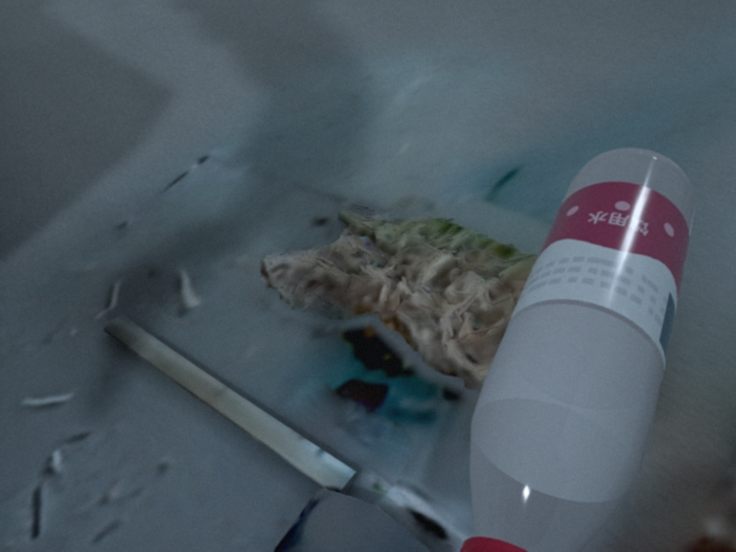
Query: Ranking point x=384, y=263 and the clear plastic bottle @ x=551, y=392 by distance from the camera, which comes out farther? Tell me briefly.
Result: Probably point x=384, y=263.
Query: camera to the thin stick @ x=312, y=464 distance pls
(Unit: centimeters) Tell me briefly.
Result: 26.4 centimeters from the camera.
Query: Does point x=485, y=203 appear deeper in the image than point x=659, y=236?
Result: Yes
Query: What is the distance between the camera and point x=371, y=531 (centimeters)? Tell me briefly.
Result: It's about 23.6 centimeters away.
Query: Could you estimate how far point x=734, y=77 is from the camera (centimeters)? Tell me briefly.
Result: 48.3 centimeters from the camera.
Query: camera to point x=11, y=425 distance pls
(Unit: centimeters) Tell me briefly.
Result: Maybe 30.4 centimeters.
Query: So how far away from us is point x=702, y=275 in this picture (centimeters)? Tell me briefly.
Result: Roughly 33.1 centimeters from the viewpoint.
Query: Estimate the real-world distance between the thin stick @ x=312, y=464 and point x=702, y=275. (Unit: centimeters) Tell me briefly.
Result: Somewhere around 23.0 centimeters.
